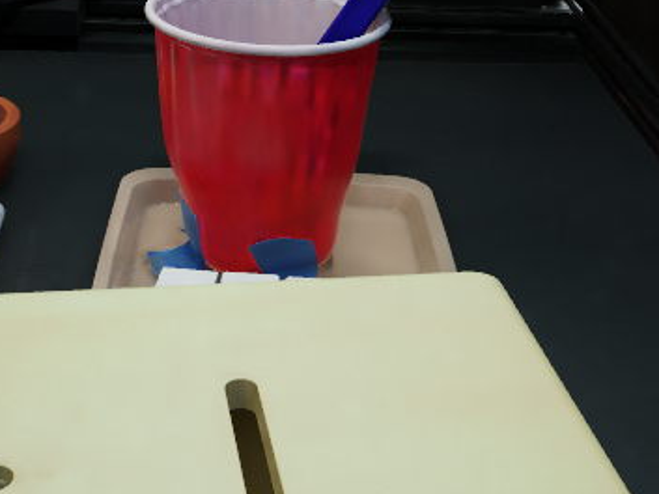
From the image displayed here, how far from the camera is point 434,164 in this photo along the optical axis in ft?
2.19

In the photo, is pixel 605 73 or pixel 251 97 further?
pixel 605 73

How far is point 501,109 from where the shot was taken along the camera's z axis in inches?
29.36

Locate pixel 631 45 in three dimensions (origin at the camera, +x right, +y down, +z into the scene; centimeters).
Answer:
(19.8, -13.2, 82.3)

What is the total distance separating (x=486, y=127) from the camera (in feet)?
2.36

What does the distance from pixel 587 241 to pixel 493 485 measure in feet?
1.17

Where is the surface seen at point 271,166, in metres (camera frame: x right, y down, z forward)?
(-0.023, -0.032, 0.501)

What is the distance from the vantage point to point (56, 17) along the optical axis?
77.6 centimetres

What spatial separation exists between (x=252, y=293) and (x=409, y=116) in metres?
0.42

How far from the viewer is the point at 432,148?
689 millimetres

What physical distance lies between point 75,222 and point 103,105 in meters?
0.14

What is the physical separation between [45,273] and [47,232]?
0.04m

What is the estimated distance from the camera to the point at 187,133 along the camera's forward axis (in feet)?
1.66

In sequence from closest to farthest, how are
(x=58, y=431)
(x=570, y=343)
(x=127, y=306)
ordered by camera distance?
(x=58, y=431) → (x=127, y=306) → (x=570, y=343)

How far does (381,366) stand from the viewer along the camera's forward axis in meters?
0.29

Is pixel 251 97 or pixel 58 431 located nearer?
pixel 58 431

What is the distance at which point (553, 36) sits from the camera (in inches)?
33.73
